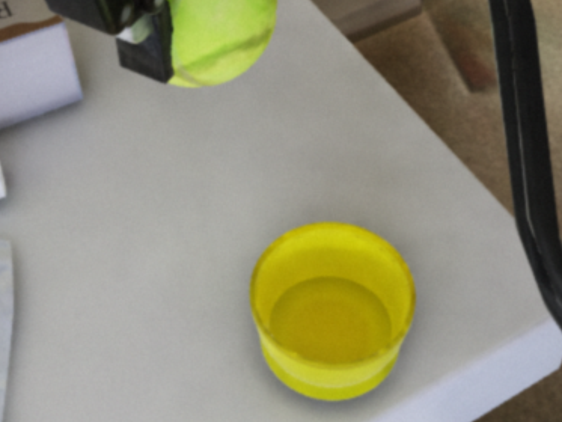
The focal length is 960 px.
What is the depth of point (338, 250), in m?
0.369
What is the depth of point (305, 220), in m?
0.406
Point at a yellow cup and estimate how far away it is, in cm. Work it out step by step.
Pixel: (324, 315)
Edge pixels: (293, 388), (361, 227)
Span in pixels = sqrt((361 - 293)**2 + (388 - 227)**2) = 175 px
Real span ~ 6.3 cm
Distance from the camera = focal length * real span / span in pixels = 960 * 6.3 / 175 = 34.6 cm
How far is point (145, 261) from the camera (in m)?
0.395
